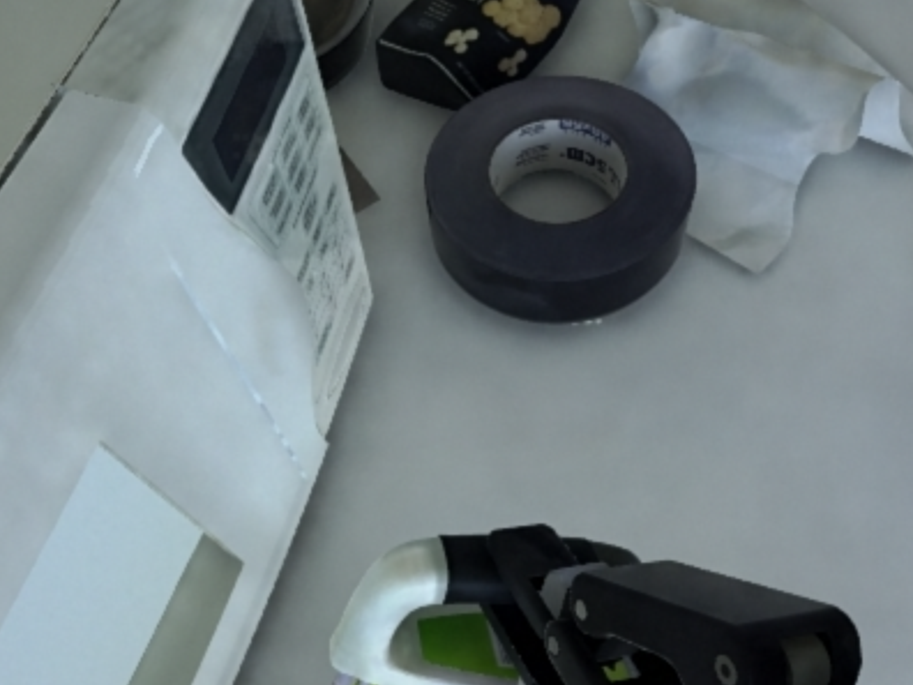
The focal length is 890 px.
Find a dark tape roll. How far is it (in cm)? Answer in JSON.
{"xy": [469, 171], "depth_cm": 52.5}
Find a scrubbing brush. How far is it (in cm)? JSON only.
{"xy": [404, 612], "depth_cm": 26.1}
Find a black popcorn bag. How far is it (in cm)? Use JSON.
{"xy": [462, 44], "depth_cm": 58.2}
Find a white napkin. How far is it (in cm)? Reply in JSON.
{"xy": [725, 81], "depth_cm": 54.3}
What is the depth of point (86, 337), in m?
0.239
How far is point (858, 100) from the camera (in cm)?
47.7
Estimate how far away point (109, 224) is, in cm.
23.7
